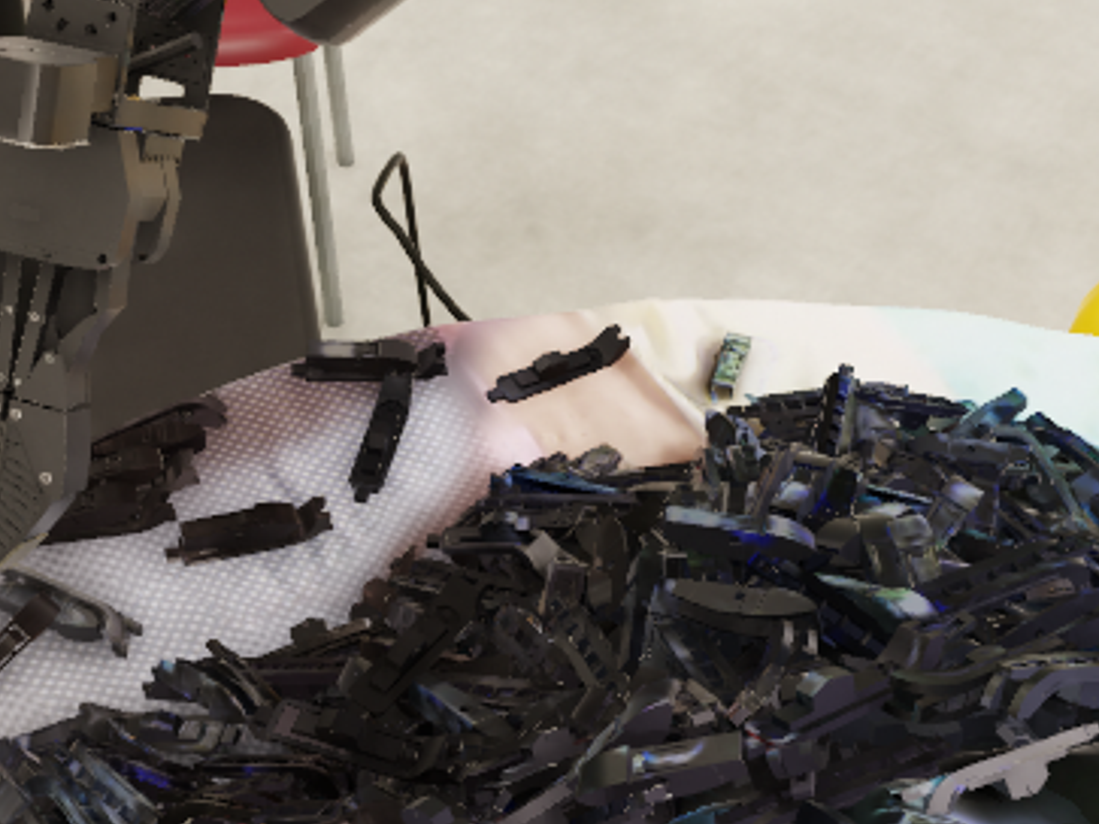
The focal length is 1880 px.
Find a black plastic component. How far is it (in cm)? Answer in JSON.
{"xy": [258, 516], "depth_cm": 84.9}
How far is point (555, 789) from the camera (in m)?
0.607
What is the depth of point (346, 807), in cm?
62.0
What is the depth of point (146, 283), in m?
1.663
